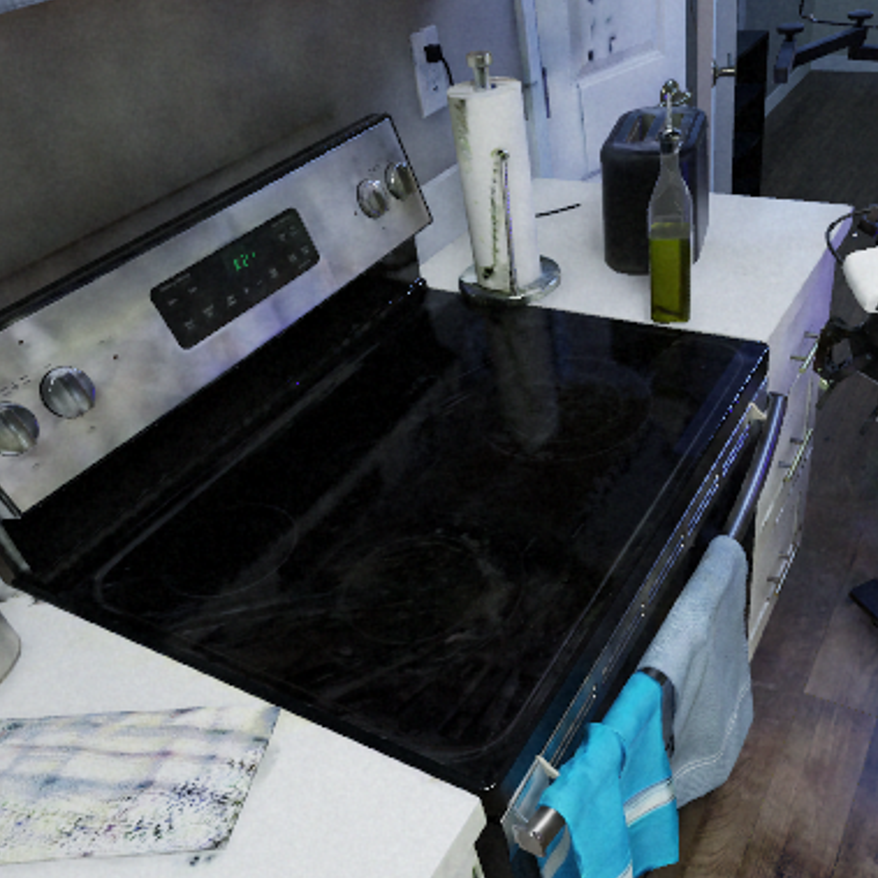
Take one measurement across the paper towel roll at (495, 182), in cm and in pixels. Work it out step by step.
Real size ≈ 28.4 cm
Edges: (484, 92), (508, 289)
Apparent size = √((508 − 484)² + (289 − 92)²) = 198 px
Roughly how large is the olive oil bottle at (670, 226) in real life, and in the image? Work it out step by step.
Real size ≈ 23.0 cm
Edges: (670, 155), (670, 323)
Apparent size = 323 − 155 = 168 px
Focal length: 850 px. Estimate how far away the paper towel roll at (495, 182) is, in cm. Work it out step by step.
Depth = focal length × real size / apparent size = 850 × 28.4 / 198 = 121.9 cm
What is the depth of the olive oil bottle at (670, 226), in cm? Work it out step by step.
Depth = focal length × real size / apparent size = 850 × 23.0 / 168 = 116.4 cm
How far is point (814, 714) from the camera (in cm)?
178.0
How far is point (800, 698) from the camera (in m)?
1.814
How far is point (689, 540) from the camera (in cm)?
104.9
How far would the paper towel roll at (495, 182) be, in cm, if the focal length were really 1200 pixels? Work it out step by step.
Depth = focal length × real size / apparent size = 1200 × 28.4 / 198 = 172.1 cm
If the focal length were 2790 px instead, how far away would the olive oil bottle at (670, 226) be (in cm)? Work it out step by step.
Depth = focal length × real size / apparent size = 2790 × 23.0 / 168 = 382.0 cm
